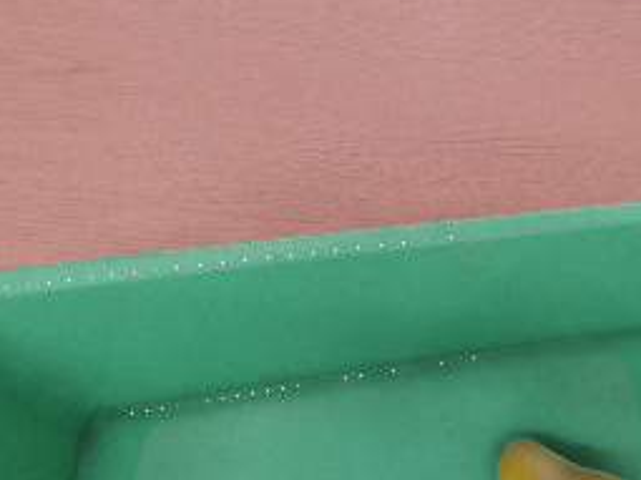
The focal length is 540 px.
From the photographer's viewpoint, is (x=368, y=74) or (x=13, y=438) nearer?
(x=13, y=438)

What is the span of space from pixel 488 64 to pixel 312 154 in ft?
0.607

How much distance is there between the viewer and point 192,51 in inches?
19.72

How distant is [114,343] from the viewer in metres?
0.302

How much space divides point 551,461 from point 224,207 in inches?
10.68

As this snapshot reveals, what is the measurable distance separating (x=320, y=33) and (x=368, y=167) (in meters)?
0.161

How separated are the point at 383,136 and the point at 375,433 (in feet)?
0.715

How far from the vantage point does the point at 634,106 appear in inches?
16.51

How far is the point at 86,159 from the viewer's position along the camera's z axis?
456 mm

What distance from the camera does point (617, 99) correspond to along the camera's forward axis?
16.74 inches

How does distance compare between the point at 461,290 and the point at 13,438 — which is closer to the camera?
the point at 461,290

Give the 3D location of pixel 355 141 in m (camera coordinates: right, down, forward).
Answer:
(0.031, -0.082, 0.436)

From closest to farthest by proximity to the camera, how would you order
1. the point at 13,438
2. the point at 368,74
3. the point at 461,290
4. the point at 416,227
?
the point at 416,227 < the point at 461,290 < the point at 13,438 < the point at 368,74

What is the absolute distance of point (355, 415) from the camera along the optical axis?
0.342 metres

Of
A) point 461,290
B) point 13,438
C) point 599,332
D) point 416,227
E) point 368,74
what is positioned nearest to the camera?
point 416,227

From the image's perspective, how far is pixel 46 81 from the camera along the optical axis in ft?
1.634

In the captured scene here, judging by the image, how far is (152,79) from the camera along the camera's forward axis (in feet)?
1.605

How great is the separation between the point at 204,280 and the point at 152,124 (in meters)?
0.245

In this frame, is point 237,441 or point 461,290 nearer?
point 461,290

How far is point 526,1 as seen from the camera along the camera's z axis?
1.625 ft

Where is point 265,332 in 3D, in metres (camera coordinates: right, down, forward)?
(-0.022, 0.043, 0.304)

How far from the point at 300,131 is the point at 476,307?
0.722 ft

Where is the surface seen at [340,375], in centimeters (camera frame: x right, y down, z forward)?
(1.8, 7.8, 35.2)
